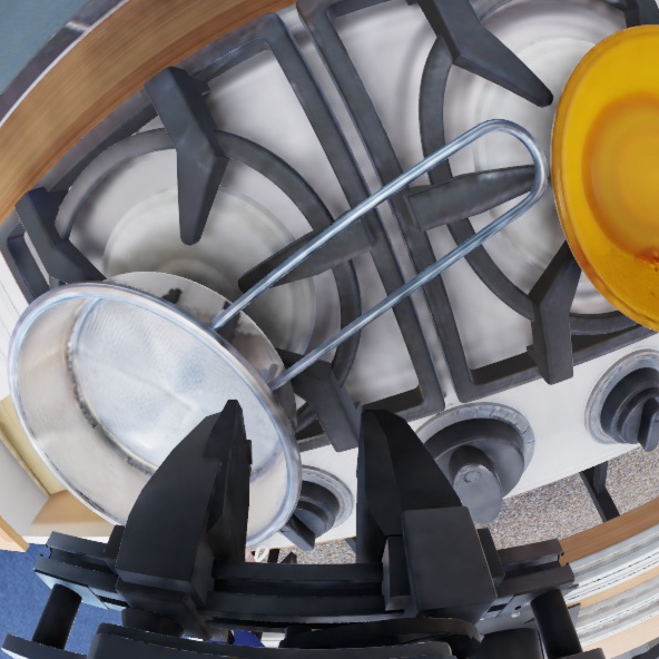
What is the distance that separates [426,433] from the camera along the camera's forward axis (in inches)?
5.48

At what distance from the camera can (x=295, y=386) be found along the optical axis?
11.4cm

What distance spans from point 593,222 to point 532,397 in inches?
2.87

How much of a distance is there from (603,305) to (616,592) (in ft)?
1.121

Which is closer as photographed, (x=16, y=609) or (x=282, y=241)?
(x=282, y=241)

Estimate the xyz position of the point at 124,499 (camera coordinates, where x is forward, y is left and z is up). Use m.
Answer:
(0.118, 0.077, -0.063)

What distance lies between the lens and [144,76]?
0.103m

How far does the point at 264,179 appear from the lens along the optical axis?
107mm

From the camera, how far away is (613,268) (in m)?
0.080

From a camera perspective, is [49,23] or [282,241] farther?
[282,241]

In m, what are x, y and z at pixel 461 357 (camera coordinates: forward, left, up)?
(0.116, -0.042, -0.009)

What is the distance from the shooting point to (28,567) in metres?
0.533

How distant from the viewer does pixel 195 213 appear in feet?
0.309

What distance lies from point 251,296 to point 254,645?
30.4 centimetres

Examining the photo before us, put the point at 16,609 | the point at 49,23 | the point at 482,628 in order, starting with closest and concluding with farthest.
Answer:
the point at 49,23, the point at 482,628, the point at 16,609

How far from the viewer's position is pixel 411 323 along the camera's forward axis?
112 millimetres

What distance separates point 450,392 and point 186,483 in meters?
0.102

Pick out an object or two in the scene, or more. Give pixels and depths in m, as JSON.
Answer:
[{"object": "silver metal pan", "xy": [124, 360], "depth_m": 0.114}, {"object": "stove knob", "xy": [643, 414], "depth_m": 0.111}]
